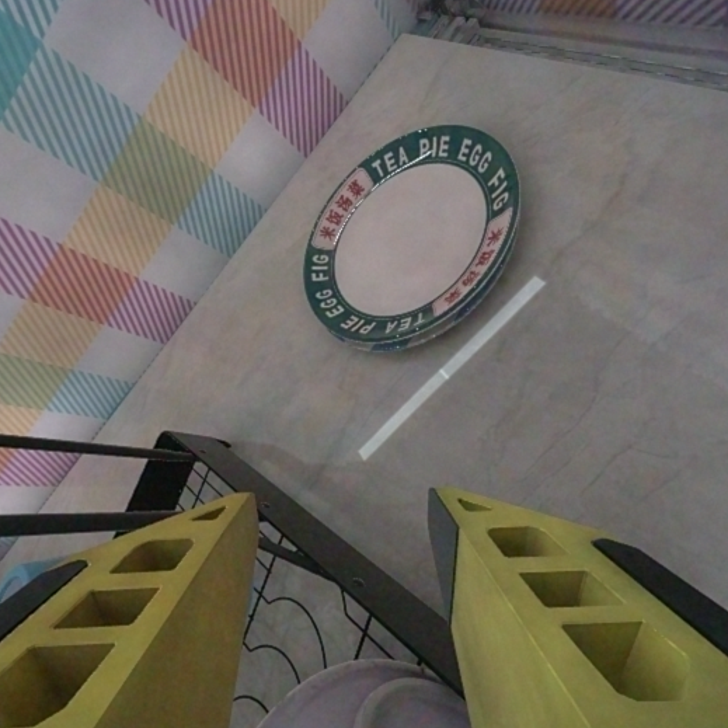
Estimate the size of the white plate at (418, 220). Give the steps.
True size ≈ 19.7 cm
Edge pixels: (322, 323), (501, 144)
Size in the image = √((501 - 322)² + (323 - 144)²) = 253 px
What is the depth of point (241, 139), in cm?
45.5
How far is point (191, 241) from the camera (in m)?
0.503
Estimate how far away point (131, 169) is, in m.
0.421
